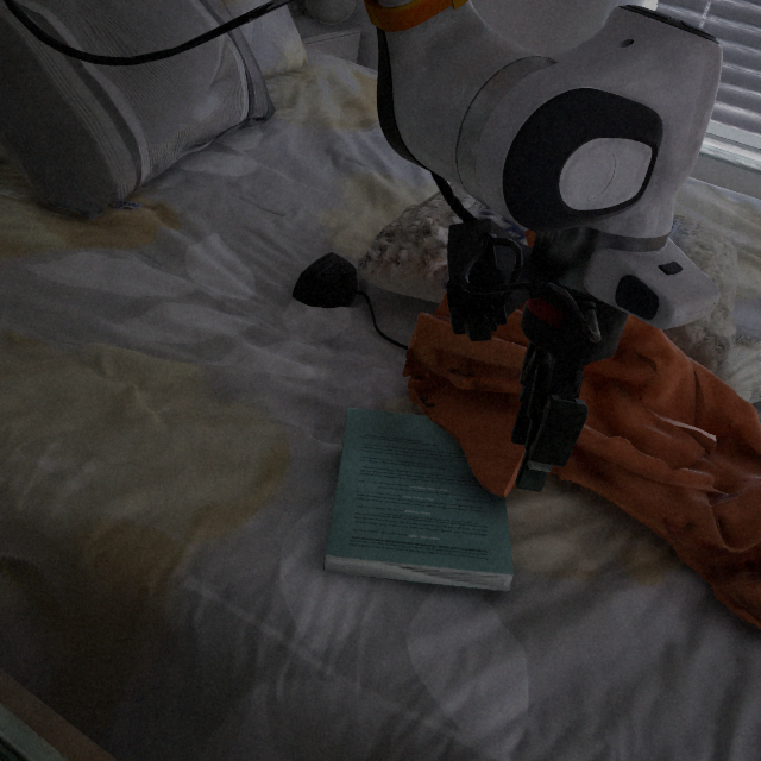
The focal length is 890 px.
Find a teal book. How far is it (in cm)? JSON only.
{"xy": [409, 490], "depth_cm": 83.8}
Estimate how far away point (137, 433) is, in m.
0.843
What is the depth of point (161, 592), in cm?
73.4
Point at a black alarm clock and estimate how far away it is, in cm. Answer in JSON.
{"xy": [320, 278], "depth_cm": 116.8}
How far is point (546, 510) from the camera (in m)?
0.892
